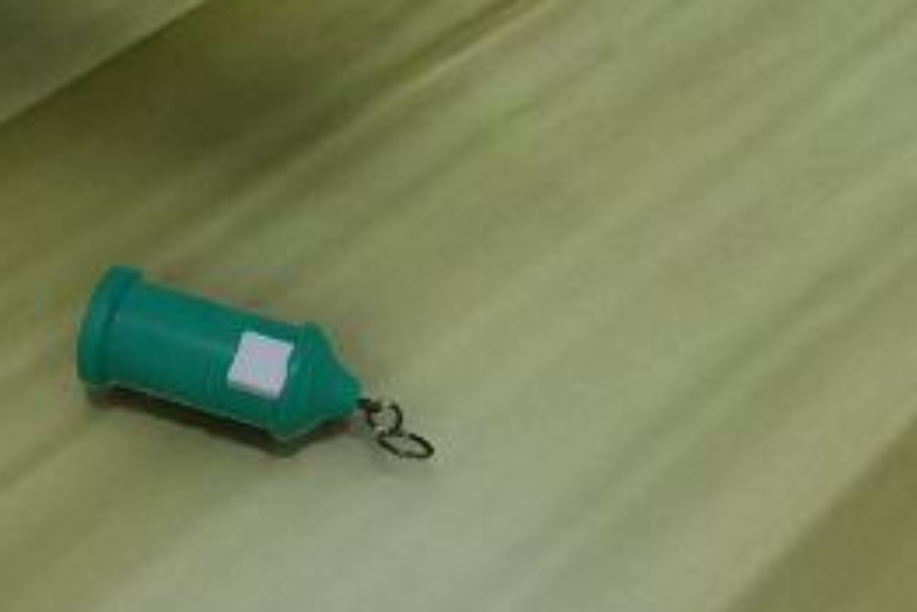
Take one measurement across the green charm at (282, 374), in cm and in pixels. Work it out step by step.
Real span ≈ 4.7 cm
Edge pixels: (84, 318), (398, 407)
Span in the image = √((398 - 84)² + (407 - 318)²) = 326 px
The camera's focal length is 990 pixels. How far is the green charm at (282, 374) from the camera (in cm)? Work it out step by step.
Distance from the camera = focal length × real span / span in the image = 990 × 4.7 / 326 = 14.3 cm
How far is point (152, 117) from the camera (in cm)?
17.8
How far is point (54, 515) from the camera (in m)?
0.15
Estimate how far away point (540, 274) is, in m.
0.17
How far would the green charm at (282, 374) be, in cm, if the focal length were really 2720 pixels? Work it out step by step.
Distance from the camera = focal length × real span / span in the image = 2720 × 4.7 / 326 = 39.2 cm
